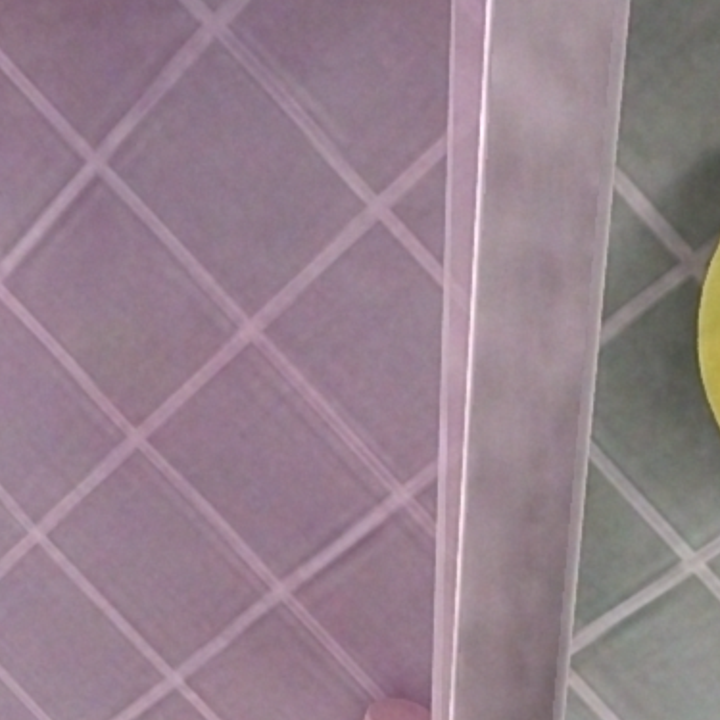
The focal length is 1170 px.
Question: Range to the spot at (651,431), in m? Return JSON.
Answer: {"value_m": 0.227}

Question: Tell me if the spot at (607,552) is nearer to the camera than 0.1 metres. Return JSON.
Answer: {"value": false}

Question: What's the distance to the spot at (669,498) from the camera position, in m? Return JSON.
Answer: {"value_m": 0.230}

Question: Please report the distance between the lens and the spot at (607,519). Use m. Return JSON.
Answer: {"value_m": 0.235}

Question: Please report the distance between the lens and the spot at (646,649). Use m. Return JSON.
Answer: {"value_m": 0.241}

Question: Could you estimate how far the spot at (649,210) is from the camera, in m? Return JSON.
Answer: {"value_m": 0.215}

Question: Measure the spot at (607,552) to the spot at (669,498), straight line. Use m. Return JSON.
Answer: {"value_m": 0.017}

